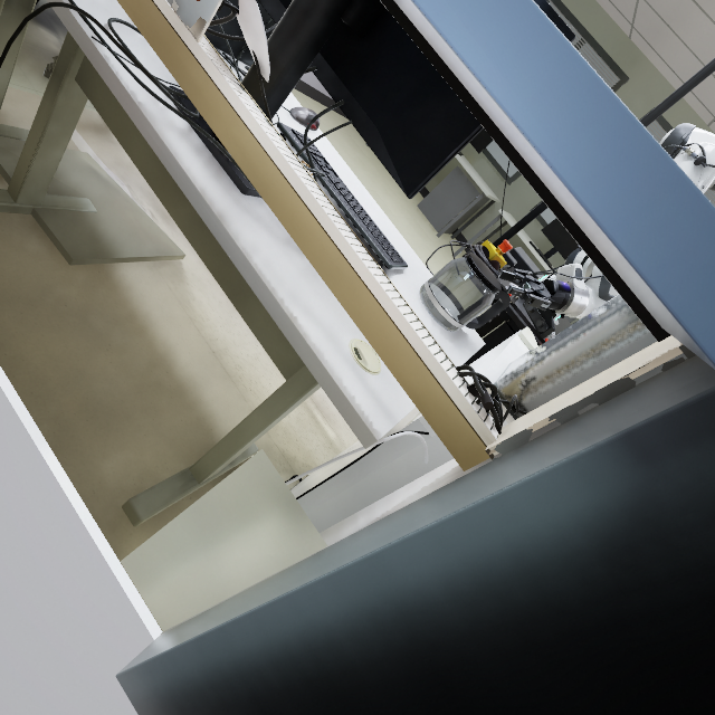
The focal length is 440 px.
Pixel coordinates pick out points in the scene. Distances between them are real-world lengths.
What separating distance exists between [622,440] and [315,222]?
422 mm

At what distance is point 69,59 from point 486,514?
1301 mm

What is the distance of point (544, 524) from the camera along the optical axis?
40.2 cm

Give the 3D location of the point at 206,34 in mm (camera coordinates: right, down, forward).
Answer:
(-369, -788, 1064)

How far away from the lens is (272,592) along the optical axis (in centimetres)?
62.5

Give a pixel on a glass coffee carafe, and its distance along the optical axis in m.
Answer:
(439, 294), 1.044 m

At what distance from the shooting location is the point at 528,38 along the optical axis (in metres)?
0.274

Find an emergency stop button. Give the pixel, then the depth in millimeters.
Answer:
[498,260], 1524 millimeters

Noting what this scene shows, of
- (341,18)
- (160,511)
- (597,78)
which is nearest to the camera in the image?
(597,78)

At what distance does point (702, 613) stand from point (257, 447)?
1.139 meters

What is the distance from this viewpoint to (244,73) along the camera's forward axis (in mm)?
1135

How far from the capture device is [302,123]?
1.250 meters

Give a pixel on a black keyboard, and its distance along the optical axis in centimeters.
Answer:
(335, 186), 105.9 centimeters

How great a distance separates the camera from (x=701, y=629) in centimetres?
36.1

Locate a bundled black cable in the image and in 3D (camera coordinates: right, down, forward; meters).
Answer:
[484, 397], at (0.155, 0.049, 0.534)

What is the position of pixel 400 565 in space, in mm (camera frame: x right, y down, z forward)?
(48, 230, 483)

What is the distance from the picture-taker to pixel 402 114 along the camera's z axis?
74.0cm

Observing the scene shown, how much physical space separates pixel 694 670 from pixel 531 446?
0.221 meters

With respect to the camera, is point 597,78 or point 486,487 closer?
point 597,78

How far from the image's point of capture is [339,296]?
1.894 feet

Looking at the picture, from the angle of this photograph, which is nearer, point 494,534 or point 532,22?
point 532,22
